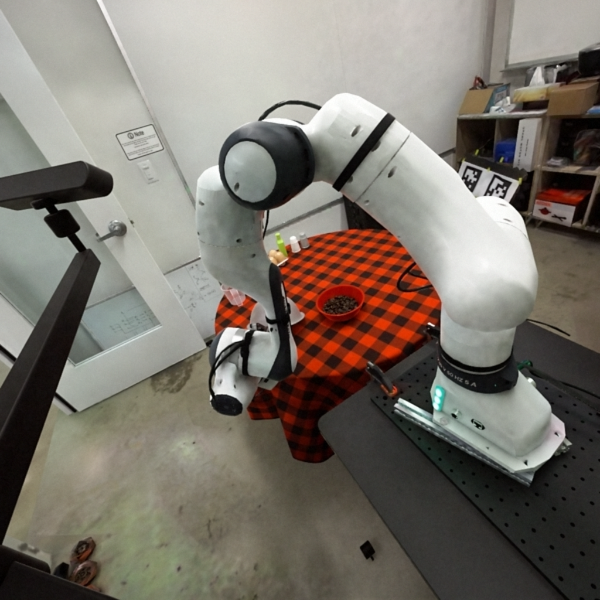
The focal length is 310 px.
Query: Judging by depth only, is the red bowl at (357, 294) nearer to the viewer than pixel (246, 171)? (yes/no)
Result: no
Query: distance from camera to pixel (417, 440)?
Result: 62.4 cm
Query: Tell me the distance between pixel (181, 194) and the red bowl at (357, 294).
Result: 141.8 cm
Query: What's nearer the camera in this picture, pixel (158, 383) or pixel (329, 281)?
Result: pixel (329, 281)
Query: How far into the scene is pixel (181, 194), counting from the camera?
Result: 191.2 cm
